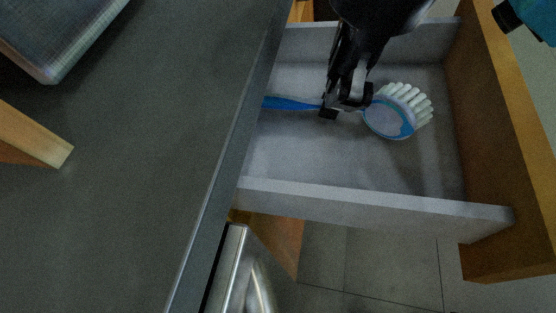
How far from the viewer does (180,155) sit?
16.8 centimetres

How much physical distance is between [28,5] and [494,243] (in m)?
0.393

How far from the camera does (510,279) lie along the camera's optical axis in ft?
0.644

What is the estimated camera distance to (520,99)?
7.71 inches

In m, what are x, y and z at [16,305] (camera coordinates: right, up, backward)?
(-0.139, -0.079, -0.133)

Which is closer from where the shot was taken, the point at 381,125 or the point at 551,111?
the point at 381,125

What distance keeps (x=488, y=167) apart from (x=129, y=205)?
27.6cm

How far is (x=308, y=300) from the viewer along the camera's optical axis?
85.2cm

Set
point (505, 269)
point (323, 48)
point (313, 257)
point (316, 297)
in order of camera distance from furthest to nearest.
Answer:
point (313, 257) → point (316, 297) → point (323, 48) → point (505, 269)

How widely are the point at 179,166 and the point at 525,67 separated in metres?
1.697

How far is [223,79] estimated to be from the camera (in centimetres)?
20.2

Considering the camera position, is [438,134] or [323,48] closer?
[438,134]

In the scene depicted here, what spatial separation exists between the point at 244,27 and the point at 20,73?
7.44 inches

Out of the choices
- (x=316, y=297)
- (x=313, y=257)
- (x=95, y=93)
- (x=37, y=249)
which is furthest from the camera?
(x=313, y=257)

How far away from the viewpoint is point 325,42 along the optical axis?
0.342m

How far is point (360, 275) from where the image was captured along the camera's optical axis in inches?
34.08

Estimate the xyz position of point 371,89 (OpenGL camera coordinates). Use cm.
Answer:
(7.4, 5.3, -19.8)

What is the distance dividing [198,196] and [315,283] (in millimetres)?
857

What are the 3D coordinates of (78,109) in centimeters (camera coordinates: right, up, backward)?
(-16.9, 4.0, -21.2)

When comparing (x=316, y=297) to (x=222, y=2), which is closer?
(x=222, y=2)

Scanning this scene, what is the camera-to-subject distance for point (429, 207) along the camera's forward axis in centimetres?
18.8

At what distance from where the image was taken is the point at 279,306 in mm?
361

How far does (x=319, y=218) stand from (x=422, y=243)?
2.721ft
